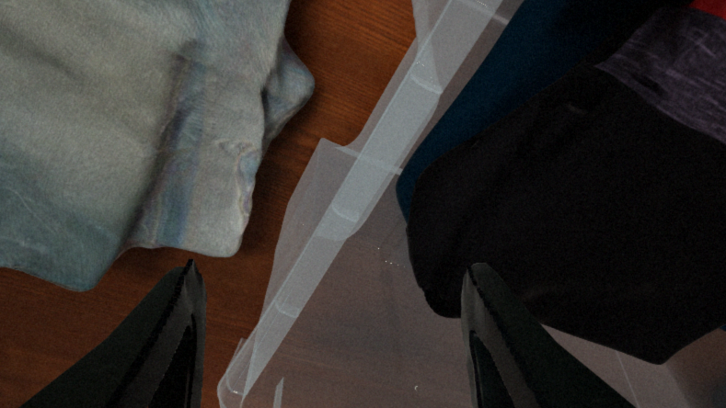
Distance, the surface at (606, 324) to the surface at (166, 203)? 28 centimetres.
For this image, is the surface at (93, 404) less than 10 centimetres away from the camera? Yes.
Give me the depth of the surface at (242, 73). 24 centimetres.
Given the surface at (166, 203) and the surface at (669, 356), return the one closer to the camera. The surface at (166, 203).
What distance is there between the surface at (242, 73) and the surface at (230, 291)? 20 centimetres.
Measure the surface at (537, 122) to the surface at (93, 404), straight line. 22 centimetres.
